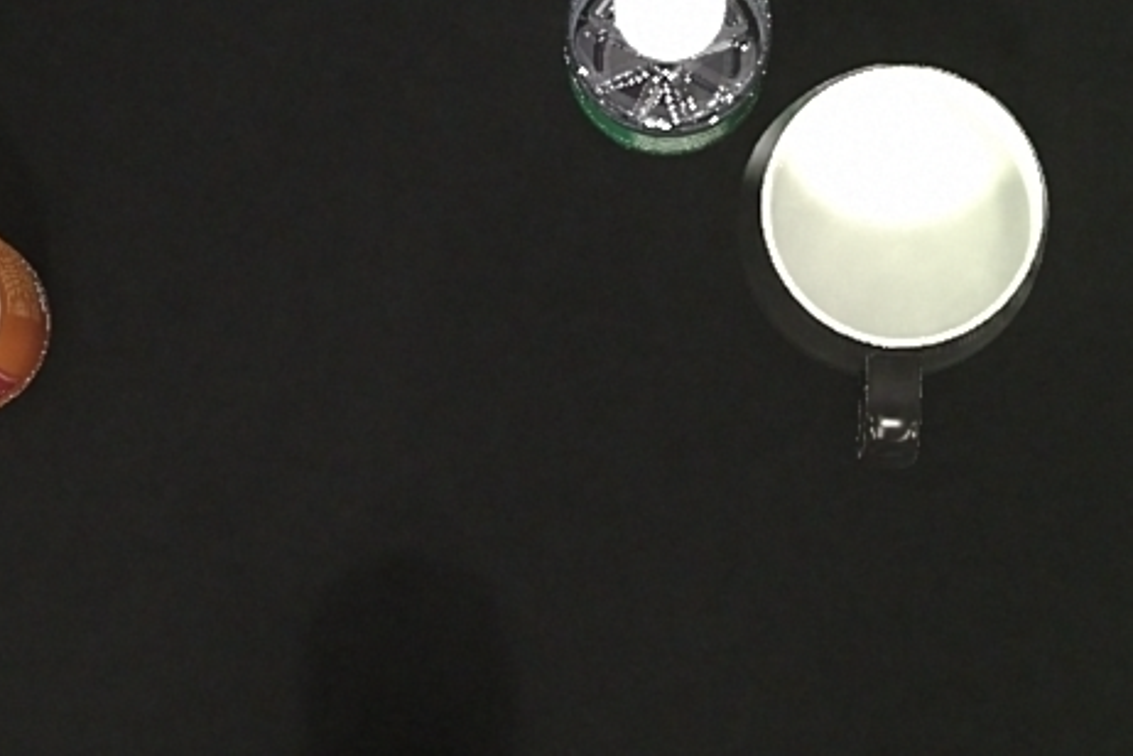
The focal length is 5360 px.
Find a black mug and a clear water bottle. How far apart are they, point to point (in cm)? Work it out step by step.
Black mug: pixel (928, 219), depth: about 164.3 cm
Clear water bottle: pixel (695, 3), depth: about 147.8 cm
Difference in the image plane: about 10.0 cm
Depth difference = 164.3 - 147.8 = 16.5 cm
Distance = sqrt(difference in the image plane^2 + depth difference^2) = sqrt(10.0^2 + 16.5^2) = 19.3 cm
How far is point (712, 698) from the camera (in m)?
1.645
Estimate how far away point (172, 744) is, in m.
1.653
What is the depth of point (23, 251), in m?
1.663
